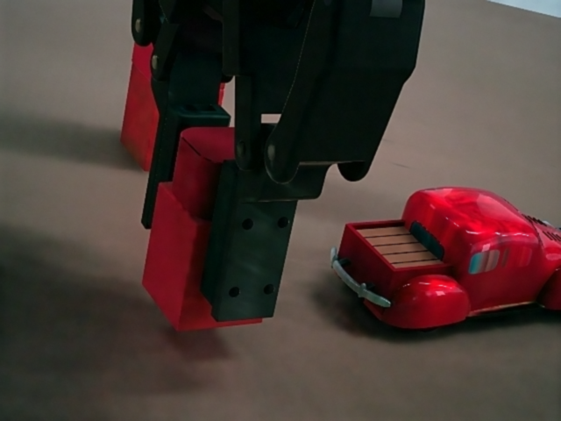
### Tell me the distance from the camera to the red toy car near (x=458, y=244).
426 millimeters, roughly.

### Work out how far the point at (x=470, y=153) is from the camera's viewpoint.
Around 604 millimeters.

### Work out whether the point at (x=54, y=89) or the point at (x=161, y=393) is the more distant one.
The point at (x=54, y=89) is deeper.

### Note to self: check how much farther the point at (x=510, y=28) is from the camera than the point at (x=314, y=408).
Just about 456 millimeters.

### does the point at (x=205, y=308) exceed 500 millimeters in distance from the camera
Yes or no?
No

